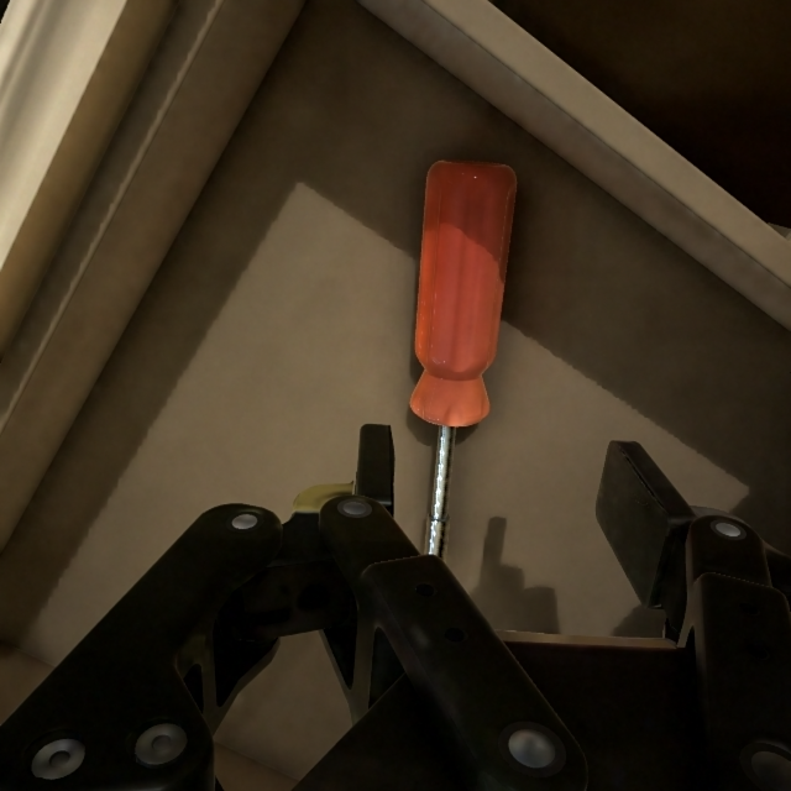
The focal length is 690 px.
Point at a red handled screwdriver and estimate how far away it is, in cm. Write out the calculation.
Pixel: (464, 260)
Opposite edges: (417, 357), (490, 365)
Size in the image = √((490 − 417)² + (365 − 357)²) = 73 px
Physical size ≈ 2.6 cm
Depth = focal length × physical size / size in the image = 690 × 2.6 / 73 = 24.6 cm
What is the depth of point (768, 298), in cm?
22.3
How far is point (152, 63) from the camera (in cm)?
15.5
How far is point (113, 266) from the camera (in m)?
0.195
